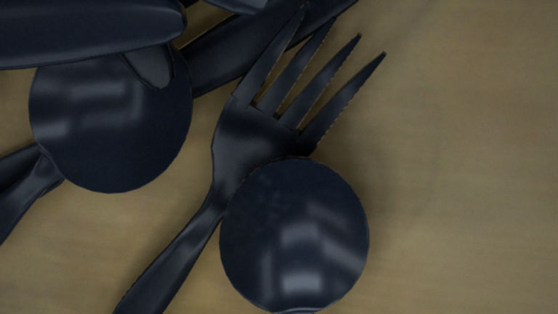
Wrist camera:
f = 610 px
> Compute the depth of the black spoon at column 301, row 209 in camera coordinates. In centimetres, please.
15.2 centimeters or so.
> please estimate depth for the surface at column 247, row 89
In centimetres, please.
Roughly 13.8 centimeters from the viewpoint.
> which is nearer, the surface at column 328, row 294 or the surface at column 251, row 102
That would be the surface at column 251, row 102.
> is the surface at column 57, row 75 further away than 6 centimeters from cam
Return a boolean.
true
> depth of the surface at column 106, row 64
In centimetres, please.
It's roughly 13.8 centimeters from the lens.
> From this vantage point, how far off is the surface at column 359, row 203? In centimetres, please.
It's 14.3 centimeters away.
